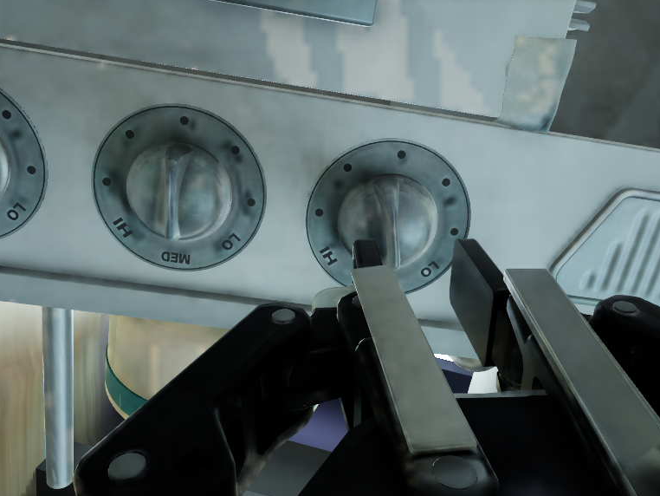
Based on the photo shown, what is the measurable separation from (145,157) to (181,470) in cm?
12.8

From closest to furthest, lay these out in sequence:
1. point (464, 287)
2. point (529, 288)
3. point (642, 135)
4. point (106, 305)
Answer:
point (529, 288)
point (464, 287)
point (106, 305)
point (642, 135)

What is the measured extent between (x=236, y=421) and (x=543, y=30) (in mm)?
151

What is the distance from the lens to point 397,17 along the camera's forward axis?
17.6 cm

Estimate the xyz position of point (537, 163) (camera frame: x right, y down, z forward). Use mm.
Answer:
(73, -30, 198)

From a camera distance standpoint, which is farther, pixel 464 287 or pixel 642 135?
pixel 642 135

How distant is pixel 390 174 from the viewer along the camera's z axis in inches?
7.69

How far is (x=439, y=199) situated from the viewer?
7.90 inches

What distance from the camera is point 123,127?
0.188 meters

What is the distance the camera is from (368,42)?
0.586 feet

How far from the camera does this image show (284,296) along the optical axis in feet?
0.700

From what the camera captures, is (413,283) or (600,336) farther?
(413,283)

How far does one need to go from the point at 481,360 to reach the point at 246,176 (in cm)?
9.9

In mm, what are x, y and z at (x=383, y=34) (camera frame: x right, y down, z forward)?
(17, -67, 178)

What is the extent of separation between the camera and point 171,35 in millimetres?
176

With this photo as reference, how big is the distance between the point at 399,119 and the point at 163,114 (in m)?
0.079

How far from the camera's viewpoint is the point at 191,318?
0.210 m

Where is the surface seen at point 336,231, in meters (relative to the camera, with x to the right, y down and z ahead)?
(0.002, -0.006, 0.204)

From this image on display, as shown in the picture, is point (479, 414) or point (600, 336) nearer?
point (479, 414)

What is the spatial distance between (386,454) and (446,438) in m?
0.015

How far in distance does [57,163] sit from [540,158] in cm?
16.6

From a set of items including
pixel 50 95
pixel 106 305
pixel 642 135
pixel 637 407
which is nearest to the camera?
pixel 637 407

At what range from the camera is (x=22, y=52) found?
0.179 metres
